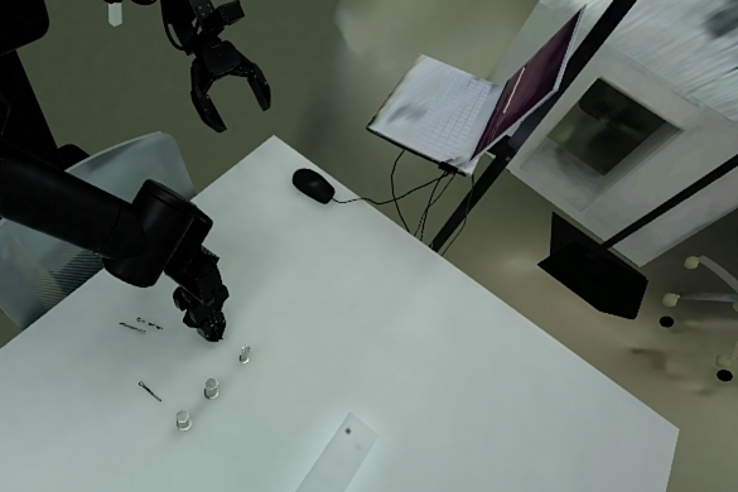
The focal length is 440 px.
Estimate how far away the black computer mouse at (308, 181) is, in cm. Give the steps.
True span ≈ 11.1 cm
Edges: (294, 173), (332, 196)
Apparent span = √((332 - 294)² + (196 - 173)²) = 44 px
Distance from the camera = focal length × true span / apparent span = 440 × 11.1 / 44 = 111.0 cm
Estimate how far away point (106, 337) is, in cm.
83.2
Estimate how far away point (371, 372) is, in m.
0.907
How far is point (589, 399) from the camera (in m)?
0.983
